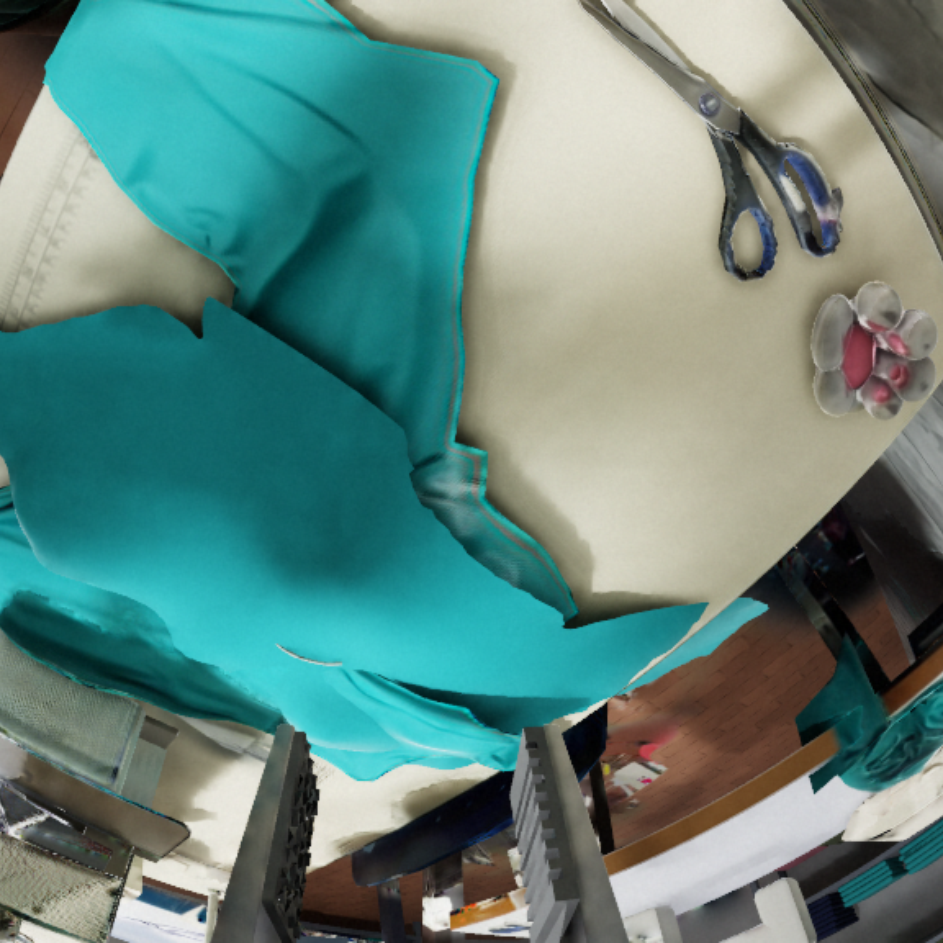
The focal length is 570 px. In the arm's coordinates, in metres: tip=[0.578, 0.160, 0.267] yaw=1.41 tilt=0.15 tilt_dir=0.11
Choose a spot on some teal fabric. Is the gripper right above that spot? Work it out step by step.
Teal fabric: pixel (223, 531)
Where the gripper would land: (400, 393)
Error right in the image ≈ -0.101 m
Error up in the image ≈ -0.081 m
Image right, in the arm's axes = (cos(yaw), sin(yaw)) = (cos(1.41), sin(1.41)) = (0.160, 0.987)
Image up, in the arm's axes = (-sin(yaw), cos(yaw)) = (-0.987, 0.160)
Move = error right * image right + error up * image up = -0.101 * (0.160, 0.987) + (-0.081) * (-0.987, 0.160) = (0.064, -0.113) m
New position = tip + move = (0.578, 0.160) + (0.064, -0.113) = (0.642, 0.047) m
Distance to move = sqrt(0.064^2 + (-0.113)^2) = 0.130 m
Lined up (within 0.02 m)? 0.130 >= 0.02, so no
